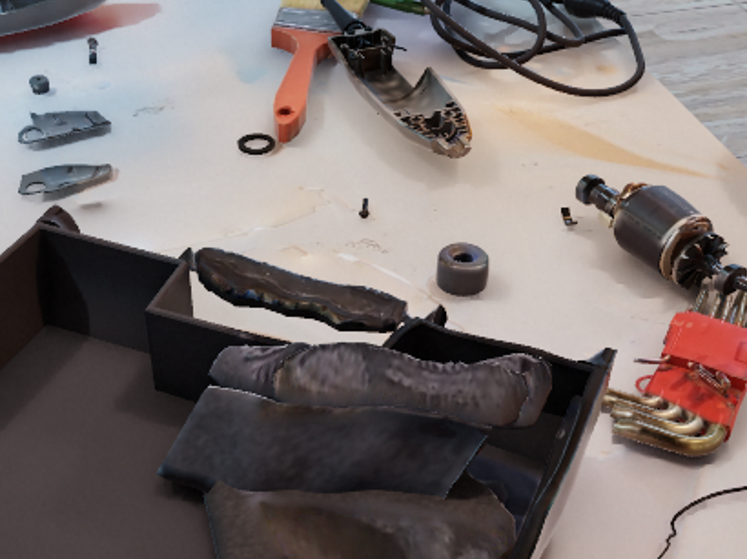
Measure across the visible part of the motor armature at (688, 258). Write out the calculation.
Actual size ≈ 3.3 cm
Endpoints: (674, 280), (712, 226)
Size in the image = √((712 - 674)² + (280 - 226)²) = 66 px
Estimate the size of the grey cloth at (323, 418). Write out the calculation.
Actual size ≈ 13.9 cm
Endpoints: (189, 415), (535, 423)
Size in the image = √((535 - 189)² + (423 - 415)²) = 346 px
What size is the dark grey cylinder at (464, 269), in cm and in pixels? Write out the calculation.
Actual size ≈ 2.7 cm
Endpoints: (435, 269), (490, 269)
Size in the image = 490 - 435 = 55 px
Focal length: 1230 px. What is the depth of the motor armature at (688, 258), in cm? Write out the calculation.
Distance from the camera = focal length × actual size / size in the image = 1230 × 3.3 / 66 = 61.5 cm
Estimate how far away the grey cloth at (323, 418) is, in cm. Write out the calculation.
Distance from the camera = focal length × actual size / size in the image = 1230 × 13.9 / 346 = 49.4 cm
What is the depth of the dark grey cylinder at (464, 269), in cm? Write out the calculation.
Distance from the camera = focal length × actual size / size in the image = 1230 × 2.7 / 55 = 60.4 cm
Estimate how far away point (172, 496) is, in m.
0.504
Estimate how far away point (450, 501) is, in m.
0.477
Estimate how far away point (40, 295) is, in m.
0.591
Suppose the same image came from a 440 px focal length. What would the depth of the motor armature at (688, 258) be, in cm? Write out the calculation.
Distance from the camera = focal length × actual size / size in the image = 440 × 3.3 / 66 = 22.0 cm
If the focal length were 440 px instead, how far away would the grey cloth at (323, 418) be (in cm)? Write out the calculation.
Distance from the camera = focal length × actual size / size in the image = 440 × 13.9 / 346 = 17.7 cm
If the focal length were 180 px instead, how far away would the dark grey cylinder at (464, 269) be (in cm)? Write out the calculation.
Distance from the camera = focal length × actual size / size in the image = 180 × 2.7 / 55 = 8.8 cm
